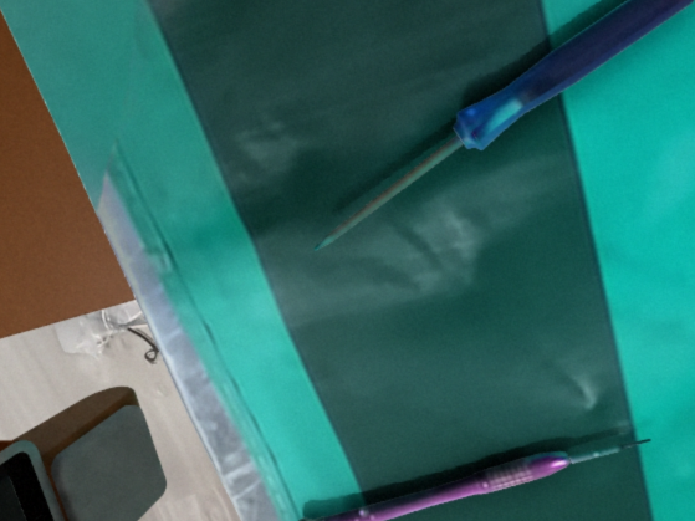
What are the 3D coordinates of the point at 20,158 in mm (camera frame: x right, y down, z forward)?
(-366, -114, 610)

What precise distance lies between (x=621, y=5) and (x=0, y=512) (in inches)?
6.50

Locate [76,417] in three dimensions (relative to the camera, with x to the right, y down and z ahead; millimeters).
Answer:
(-59, 34, 120)

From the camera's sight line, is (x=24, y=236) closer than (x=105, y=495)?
No

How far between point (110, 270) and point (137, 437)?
58.9 centimetres

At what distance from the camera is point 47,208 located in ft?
2.072

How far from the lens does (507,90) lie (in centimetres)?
14.3

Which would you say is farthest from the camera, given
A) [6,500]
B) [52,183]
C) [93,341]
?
[93,341]

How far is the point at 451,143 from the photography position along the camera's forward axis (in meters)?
0.148

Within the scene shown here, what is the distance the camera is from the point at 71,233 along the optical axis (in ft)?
2.109

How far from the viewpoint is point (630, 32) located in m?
0.136

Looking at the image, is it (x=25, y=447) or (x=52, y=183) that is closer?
(x=25, y=447)

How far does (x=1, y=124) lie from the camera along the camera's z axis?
596 mm

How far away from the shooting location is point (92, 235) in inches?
25.32

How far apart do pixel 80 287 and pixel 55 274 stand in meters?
0.033

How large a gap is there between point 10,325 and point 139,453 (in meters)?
0.690

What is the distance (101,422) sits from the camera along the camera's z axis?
0.384ft

